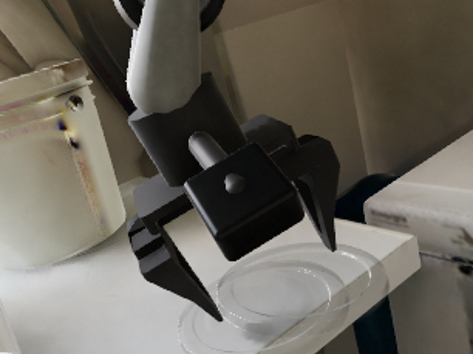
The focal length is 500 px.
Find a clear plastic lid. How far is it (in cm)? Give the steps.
Position in the image: (262, 286)
Endpoints: (216, 289), (389, 289)
Size in the image = 389 − 216 = 173 px
Real size ≈ 12.2 cm
Distance = focal length × real size ÷ size in the image = 500 × 12.2 ÷ 173 = 35.3 cm
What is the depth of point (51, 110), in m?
0.51
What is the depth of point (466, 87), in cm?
99.8
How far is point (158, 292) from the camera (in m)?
0.43
